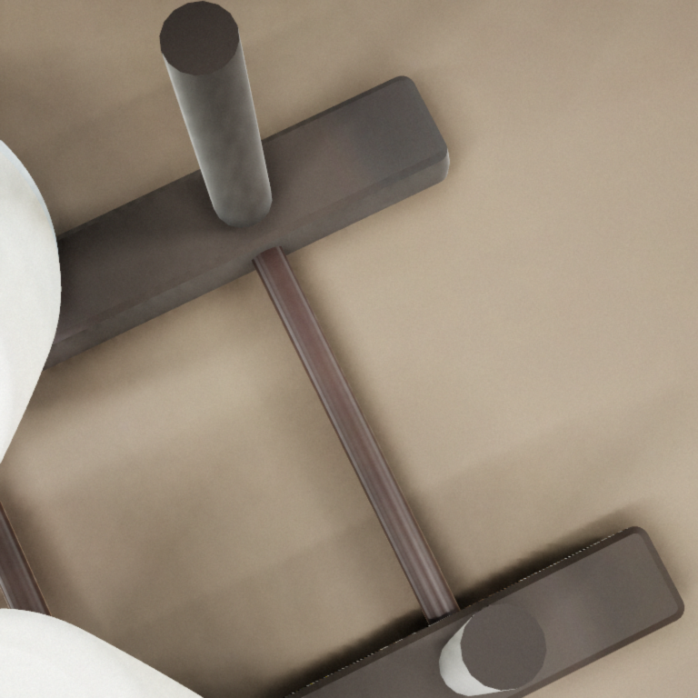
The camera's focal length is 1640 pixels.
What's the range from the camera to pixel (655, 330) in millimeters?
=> 371 mm
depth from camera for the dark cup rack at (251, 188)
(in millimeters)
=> 328 mm
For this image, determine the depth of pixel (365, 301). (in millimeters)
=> 373 mm
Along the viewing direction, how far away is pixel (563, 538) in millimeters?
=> 363 mm
